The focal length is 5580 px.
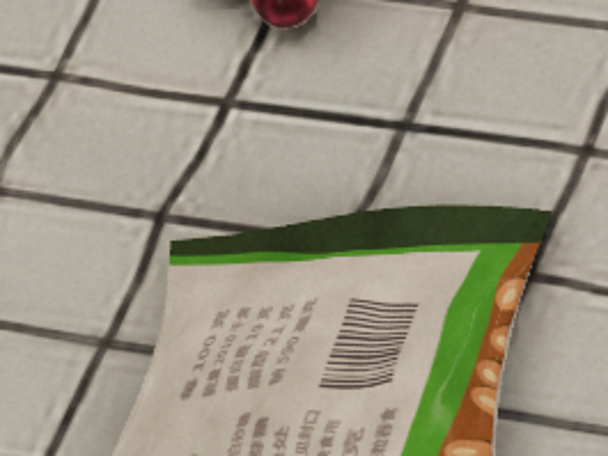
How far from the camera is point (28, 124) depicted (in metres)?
1.358

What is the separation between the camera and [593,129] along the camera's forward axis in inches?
51.53

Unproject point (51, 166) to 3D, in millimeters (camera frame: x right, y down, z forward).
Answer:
(-61, -15, 1347)

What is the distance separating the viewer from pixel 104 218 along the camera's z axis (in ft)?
4.369

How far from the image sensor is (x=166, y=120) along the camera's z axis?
53.02 inches

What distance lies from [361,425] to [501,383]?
36mm

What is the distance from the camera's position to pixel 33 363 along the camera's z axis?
130.8 centimetres

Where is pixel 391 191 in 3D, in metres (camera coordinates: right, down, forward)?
(0.021, -0.009, 1.313)

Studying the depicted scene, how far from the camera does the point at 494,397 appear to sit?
1.253 meters

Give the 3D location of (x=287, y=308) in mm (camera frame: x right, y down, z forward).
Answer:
(-4, 18, 1277)

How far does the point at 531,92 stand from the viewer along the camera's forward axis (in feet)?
4.335

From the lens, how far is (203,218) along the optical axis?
4.342 feet

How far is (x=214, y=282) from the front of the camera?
4.247ft
